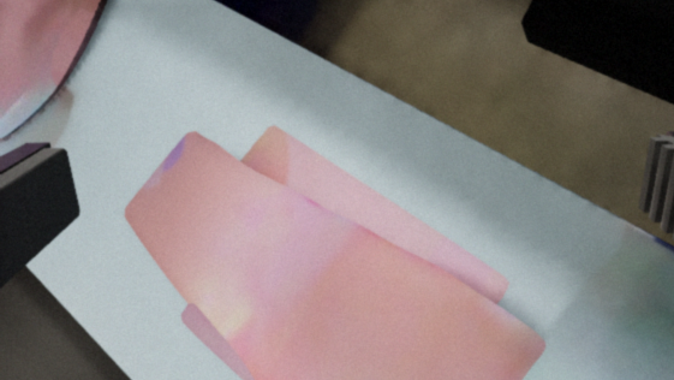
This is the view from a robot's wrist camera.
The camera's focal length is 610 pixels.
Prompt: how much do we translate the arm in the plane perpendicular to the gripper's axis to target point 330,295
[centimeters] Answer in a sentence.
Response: The alignment correction needed for point 330,295 in the gripper's frame is 2.6 cm left and 20.0 cm down.

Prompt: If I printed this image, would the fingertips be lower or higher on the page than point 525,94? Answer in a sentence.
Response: The fingertips are lower in the image.

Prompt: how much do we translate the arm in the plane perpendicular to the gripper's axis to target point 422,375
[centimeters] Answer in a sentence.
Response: The alignment correction needed for point 422,375 in the gripper's frame is 3.7 cm right and 23.0 cm down.

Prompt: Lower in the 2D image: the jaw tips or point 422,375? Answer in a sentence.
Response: Point 422,375 is lower in the 2D image.

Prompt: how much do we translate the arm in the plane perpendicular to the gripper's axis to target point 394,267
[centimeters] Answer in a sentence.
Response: The alignment correction needed for point 394,267 in the gripper's frame is 2.1 cm right and 17.4 cm down.

